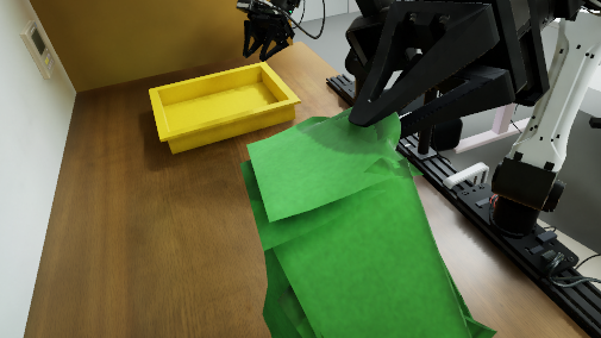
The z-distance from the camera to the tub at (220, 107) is 1093 millimeters.
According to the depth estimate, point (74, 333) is 583 millimeters from the camera.
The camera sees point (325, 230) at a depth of 173 millimeters.
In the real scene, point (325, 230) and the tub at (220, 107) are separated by 971 millimeters, point to point.
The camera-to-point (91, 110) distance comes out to 1162 millimeters.
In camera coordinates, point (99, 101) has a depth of 1202 millimeters.
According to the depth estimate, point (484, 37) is 176 millimeters from the camera.
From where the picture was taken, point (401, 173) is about 175 millimeters away.
